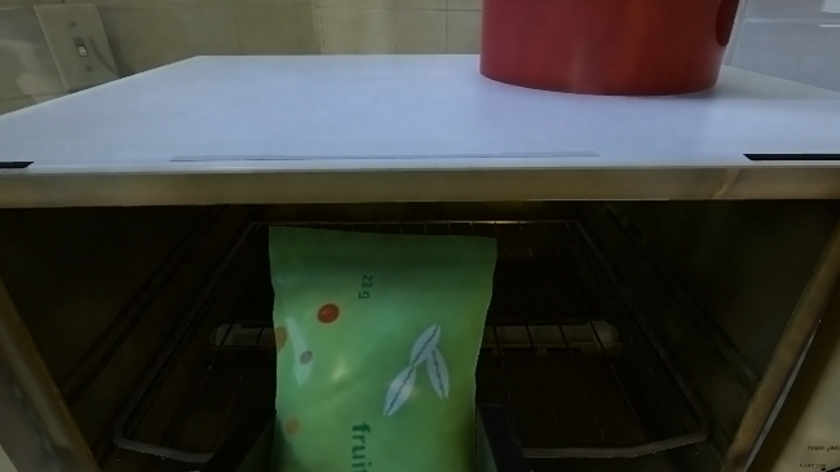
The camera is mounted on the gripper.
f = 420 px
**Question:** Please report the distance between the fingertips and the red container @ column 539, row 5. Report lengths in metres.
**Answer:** 0.170 m

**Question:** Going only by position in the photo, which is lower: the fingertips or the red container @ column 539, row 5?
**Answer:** the fingertips

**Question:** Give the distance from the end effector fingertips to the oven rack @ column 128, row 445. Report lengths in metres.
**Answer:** 0.127 m

